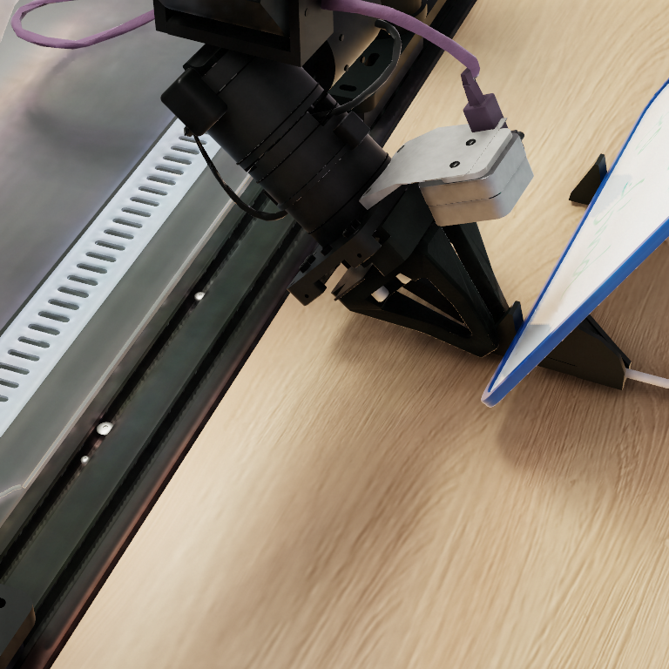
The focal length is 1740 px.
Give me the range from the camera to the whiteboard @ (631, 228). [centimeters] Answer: 79.9
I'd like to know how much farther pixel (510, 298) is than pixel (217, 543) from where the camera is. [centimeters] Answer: 13.2
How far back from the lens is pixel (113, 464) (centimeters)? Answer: 84.4
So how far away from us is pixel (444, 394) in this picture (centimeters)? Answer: 88.0
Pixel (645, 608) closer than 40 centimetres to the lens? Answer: No
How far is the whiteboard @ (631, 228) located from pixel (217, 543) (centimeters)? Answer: 24.0
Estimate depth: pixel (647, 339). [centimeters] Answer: 90.9
